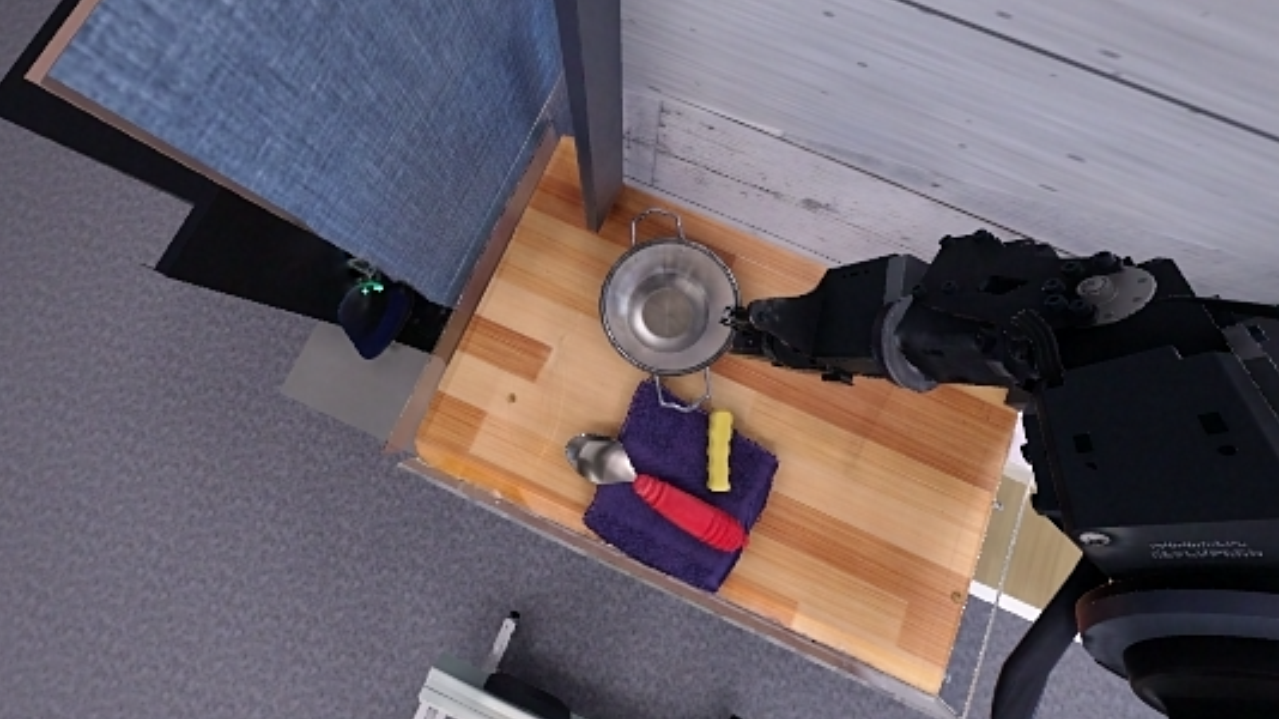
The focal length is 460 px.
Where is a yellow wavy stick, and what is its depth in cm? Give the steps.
Position in the image: (719, 456)
Opposite edges: (717, 490), (720, 410)
Apparent size = √((720 − 717)² + (490 − 410)²) = 80 px
Physical size ≈ 5.2 cm
Distance = focal length × physical size / apparent size = 460 × 5.2 / 80 = 29.9 cm
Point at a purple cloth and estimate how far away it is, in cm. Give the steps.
Position in the image: (669, 456)
Opposite edges: (627, 417), (768, 496)
Apparent size = √((768 − 627)² + (496 − 417)²) = 162 px
Physical size ≈ 11.0 cm
Distance = focal length × physical size / apparent size = 460 × 11.0 / 162 = 31.2 cm
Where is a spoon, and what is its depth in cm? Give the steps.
Position in the image: (590, 458)
Opposite edges: (567, 441), (749, 539)
Apparent size = √((749 − 567)² + (539 − 441)²) = 207 px
Physical size ≈ 13.6 cm
Distance = focal length × physical size / apparent size = 460 × 13.6 / 207 = 30.2 cm
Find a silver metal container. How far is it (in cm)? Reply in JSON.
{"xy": [669, 300], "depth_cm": 34.5}
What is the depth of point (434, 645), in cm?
85.0
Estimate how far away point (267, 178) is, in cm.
17.0
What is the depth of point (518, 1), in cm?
27.4
